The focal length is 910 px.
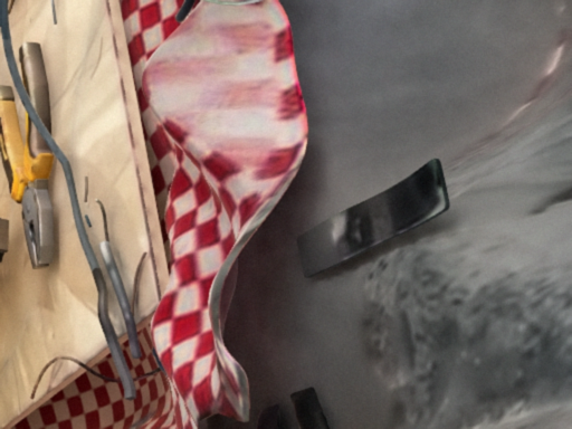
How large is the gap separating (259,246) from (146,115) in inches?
4.95

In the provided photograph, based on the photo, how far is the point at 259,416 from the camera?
0.39 meters

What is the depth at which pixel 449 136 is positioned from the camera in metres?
0.40

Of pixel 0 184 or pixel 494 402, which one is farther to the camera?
pixel 0 184

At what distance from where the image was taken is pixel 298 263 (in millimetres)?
374

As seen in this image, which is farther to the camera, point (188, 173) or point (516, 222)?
point (188, 173)

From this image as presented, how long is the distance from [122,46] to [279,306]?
19.0cm

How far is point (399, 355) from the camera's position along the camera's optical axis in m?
0.32

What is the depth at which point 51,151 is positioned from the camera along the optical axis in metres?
0.56

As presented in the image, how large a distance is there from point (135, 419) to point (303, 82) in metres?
0.30

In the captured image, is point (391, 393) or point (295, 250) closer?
point (391, 393)

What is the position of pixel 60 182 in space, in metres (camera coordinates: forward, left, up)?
(0.548, 0.136, 0.019)

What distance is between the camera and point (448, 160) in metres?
0.38

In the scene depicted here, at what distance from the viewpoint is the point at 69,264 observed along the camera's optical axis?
534mm

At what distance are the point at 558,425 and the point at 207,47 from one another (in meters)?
0.23

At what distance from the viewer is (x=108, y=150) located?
493 millimetres

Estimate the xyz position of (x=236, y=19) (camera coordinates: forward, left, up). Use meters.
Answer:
(0.397, 0.022, 0.085)
